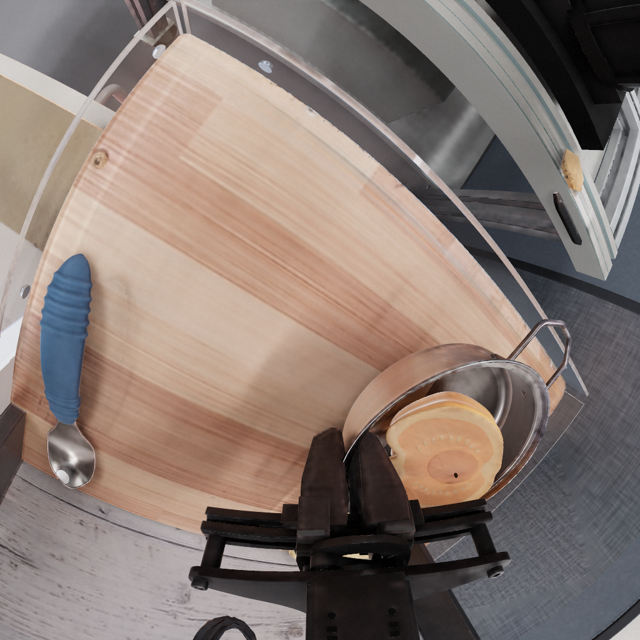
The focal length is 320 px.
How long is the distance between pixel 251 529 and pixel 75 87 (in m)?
0.79

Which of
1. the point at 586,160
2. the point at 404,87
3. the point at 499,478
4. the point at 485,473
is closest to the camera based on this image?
the point at 485,473

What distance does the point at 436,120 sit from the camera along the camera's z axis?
0.44 meters

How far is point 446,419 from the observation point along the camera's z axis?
0.10 m

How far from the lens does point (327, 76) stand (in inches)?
14.79

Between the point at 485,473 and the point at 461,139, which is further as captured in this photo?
the point at 461,139

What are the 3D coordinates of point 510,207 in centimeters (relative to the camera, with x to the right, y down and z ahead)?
(23.5, -13.8, 32.5)

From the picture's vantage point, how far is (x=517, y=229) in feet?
1.11

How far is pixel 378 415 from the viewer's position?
0.321 feet

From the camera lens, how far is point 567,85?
12.2 centimetres

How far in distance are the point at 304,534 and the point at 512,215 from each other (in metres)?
0.39

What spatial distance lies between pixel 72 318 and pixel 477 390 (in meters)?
0.18

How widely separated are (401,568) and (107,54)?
0.83 metres

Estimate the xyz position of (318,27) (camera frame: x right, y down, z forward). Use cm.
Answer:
(-0.2, -35.4, 26.7)

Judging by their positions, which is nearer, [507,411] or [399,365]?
[399,365]

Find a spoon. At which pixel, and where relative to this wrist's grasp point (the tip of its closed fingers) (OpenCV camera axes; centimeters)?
(75, 272), offset (-10.7, -7.3, -3.0)

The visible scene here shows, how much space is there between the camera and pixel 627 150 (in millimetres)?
190

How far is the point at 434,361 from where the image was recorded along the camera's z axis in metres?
0.11
